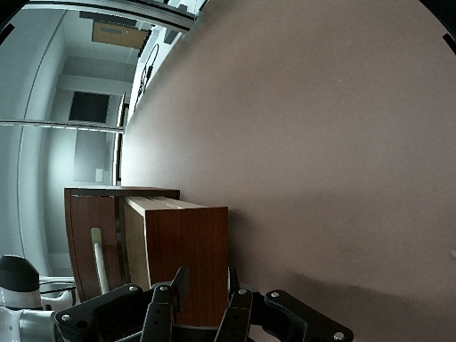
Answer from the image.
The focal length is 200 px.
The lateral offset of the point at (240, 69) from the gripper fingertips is 3.3 cm right.
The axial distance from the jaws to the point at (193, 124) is 16.9 cm.
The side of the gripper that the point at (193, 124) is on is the left.
